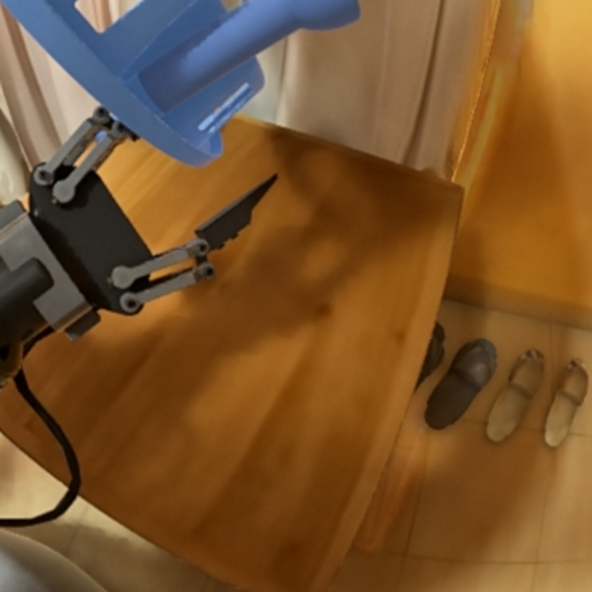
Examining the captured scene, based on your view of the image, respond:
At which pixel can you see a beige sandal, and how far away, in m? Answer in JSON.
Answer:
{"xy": [528, 385], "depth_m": 0.812}

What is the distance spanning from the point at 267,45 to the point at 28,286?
0.502 ft

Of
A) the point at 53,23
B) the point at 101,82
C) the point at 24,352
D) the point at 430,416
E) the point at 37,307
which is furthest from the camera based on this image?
the point at 430,416

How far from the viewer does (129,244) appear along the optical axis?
20.2 centimetres

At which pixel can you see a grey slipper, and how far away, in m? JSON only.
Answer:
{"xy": [467, 364], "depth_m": 0.828}

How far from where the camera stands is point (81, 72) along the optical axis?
109 mm

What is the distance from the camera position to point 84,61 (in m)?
0.106

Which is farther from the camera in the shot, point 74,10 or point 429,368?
point 429,368

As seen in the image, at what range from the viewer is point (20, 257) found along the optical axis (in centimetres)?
16.8

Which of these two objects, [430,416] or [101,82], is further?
[430,416]

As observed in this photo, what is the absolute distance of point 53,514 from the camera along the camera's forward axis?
0.208 m

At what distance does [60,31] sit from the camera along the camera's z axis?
0.094 metres

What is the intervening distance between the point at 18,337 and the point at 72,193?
7.9 cm

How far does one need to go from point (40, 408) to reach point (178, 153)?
0.517ft

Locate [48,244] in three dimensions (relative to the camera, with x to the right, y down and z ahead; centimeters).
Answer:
(-12.0, -2.1, 18.0)

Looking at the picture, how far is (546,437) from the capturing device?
0.785m

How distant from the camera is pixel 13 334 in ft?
0.574

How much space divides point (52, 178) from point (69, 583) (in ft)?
1.936

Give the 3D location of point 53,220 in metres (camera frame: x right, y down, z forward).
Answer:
(-0.120, -0.033, 0.183)
